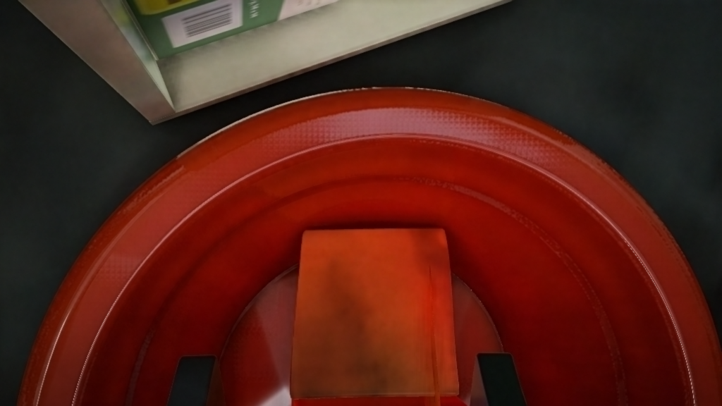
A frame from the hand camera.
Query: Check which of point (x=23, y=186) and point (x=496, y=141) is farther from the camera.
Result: point (x=23, y=186)
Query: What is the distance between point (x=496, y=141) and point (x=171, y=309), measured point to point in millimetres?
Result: 91 mm
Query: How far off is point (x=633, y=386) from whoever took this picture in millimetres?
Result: 176 mm
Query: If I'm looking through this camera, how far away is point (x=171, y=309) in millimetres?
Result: 160 mm
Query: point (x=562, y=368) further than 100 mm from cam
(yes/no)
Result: yes
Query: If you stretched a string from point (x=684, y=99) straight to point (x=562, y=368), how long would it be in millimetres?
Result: 105 mm
